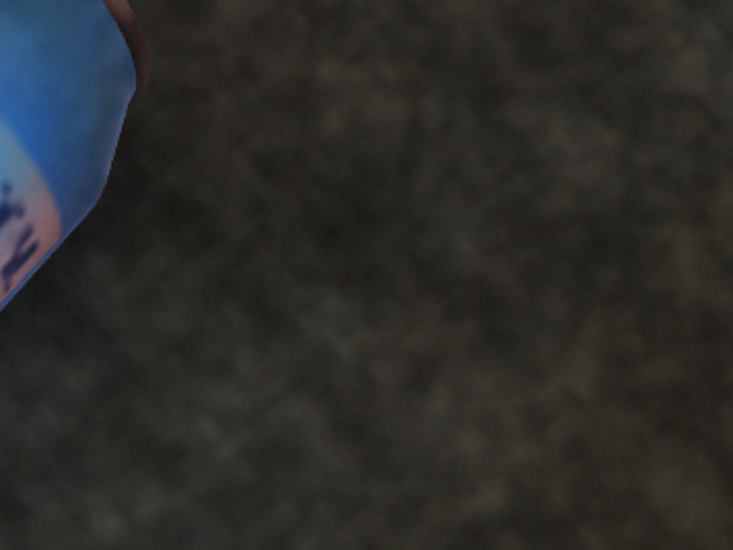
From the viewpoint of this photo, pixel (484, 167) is 43.9 cm away.
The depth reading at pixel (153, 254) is 42.5 cm.
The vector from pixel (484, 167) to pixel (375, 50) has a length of 2.6 cm.
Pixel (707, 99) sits 44.9 cm from the camera.
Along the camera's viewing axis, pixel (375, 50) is 44.2 cm out.
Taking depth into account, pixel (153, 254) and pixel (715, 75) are 9.7 cm apart.
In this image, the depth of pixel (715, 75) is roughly 45.1 cm.
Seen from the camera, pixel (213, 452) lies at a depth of 41.7 cm.
